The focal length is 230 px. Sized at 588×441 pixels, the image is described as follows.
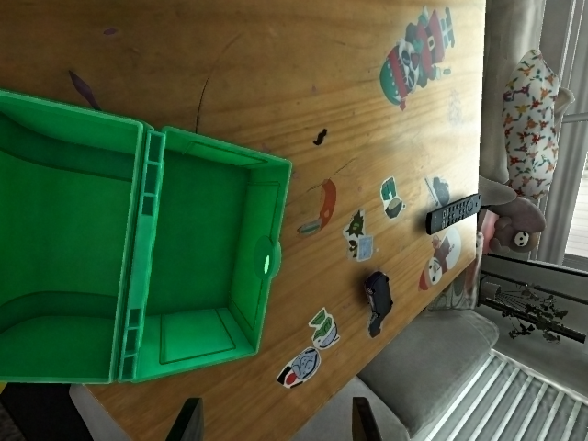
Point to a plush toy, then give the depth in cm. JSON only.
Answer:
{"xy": [502, 231], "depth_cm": 145.6}

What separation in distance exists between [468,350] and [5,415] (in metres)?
1.993

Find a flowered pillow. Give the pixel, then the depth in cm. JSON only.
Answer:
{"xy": [537, 86], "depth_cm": 100.8}

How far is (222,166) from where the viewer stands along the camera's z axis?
18.6 centimetres

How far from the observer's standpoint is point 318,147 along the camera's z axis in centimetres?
23.6

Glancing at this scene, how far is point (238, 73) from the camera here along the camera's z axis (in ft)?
0.601

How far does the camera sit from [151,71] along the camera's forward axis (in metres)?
0.154

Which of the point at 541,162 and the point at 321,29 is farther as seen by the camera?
the point at 541,162

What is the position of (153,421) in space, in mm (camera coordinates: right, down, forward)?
(-119, 171, 199)

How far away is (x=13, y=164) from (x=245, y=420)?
0.959 feet

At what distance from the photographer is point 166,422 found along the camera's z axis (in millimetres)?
205

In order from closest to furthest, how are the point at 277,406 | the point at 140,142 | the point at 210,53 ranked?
the point at 140,142 → the point at 210,53 → the point at 277,406

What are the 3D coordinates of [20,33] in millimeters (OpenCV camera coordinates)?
(-143, -98, 123)

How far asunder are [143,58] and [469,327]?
178.6 centimetres

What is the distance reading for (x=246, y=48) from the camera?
0.600 feet

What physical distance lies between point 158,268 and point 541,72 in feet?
5.145

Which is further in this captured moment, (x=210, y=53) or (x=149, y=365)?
(x=210, y=53)

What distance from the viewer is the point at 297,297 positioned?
0.259 metres

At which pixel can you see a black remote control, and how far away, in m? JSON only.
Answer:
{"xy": [446, 212], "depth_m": 0.371}

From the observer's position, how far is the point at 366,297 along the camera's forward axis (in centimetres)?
32.6
